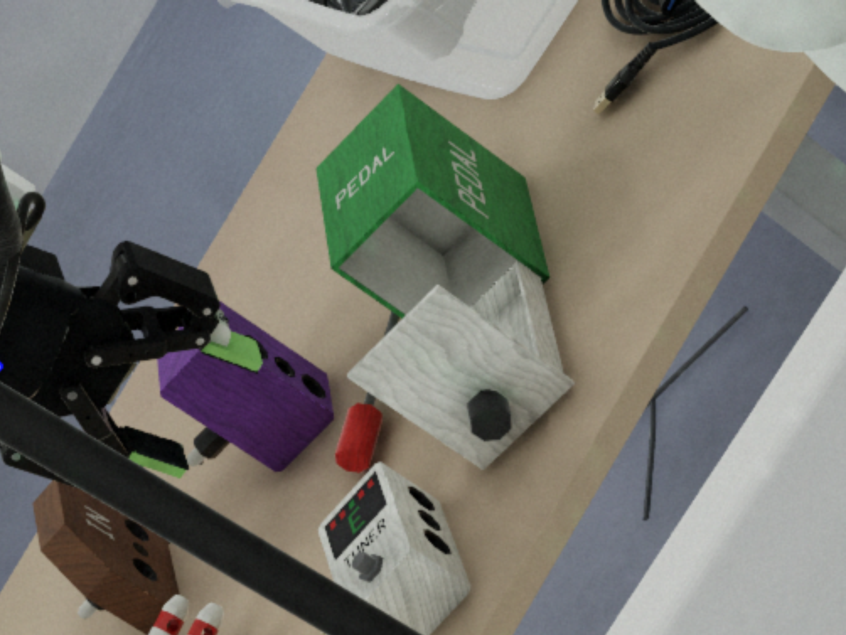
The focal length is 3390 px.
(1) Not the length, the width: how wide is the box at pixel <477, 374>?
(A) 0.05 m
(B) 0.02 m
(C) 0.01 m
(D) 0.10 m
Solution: (D)
